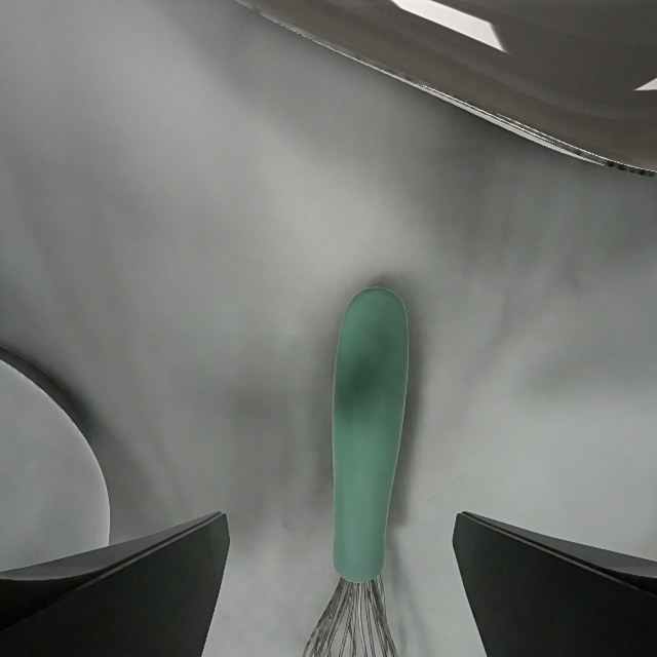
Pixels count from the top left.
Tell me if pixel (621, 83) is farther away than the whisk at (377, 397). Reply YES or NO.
NO
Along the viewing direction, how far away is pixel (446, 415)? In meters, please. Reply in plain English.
Pixel (446, 415) appears at a camera distance of 0.168 m.
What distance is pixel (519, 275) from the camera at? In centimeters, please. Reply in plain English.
Pixel (519, 275) lies at roughly 13.6 cm from the camera.
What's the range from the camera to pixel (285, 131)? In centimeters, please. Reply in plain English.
In camera coordinates, pixel (285, 131) has a depth of 12.8 cm.
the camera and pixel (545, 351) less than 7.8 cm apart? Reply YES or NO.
NO
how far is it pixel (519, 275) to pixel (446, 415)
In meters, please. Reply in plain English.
In the real scene, pixel (519, 275) and pixel (446, 415) are separated by 0.059 m, point to point.
